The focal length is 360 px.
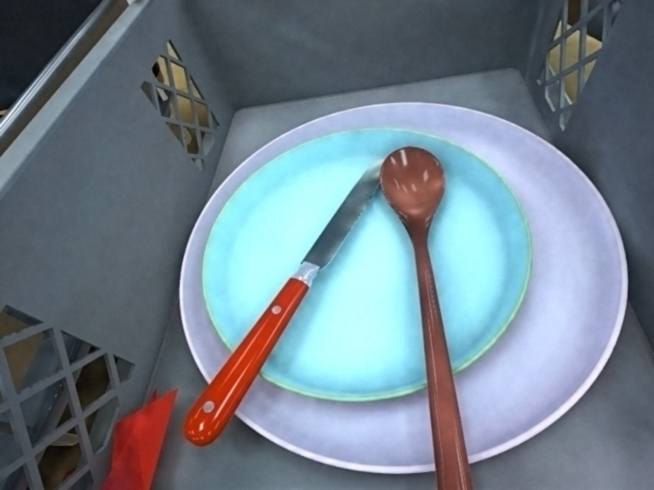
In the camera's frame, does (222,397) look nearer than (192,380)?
Yes

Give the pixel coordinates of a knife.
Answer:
[252, 358]

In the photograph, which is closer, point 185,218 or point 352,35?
point 185,218

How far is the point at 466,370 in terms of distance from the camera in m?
0.175

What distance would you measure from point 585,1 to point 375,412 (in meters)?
0.254

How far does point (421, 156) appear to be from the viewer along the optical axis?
9.77 inches

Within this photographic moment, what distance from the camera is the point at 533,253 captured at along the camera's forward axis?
8.00 inches

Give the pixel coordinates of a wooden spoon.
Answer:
[411, 179]

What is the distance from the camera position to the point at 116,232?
0.194 metres

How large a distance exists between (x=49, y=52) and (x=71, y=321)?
0.232m

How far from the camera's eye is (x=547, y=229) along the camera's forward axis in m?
0.210

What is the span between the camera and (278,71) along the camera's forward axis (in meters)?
0.321

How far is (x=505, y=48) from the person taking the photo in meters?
0.294

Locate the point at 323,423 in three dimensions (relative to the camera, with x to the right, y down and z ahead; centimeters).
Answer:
(-0.2, 8.6, 17.3)

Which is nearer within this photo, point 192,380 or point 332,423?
point 332,423

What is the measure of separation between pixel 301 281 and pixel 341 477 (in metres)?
0.093

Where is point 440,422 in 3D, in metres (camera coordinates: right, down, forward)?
(0.043, 0.067, 0.135)

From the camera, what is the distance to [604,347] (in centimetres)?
15.4

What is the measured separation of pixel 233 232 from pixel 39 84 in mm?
127
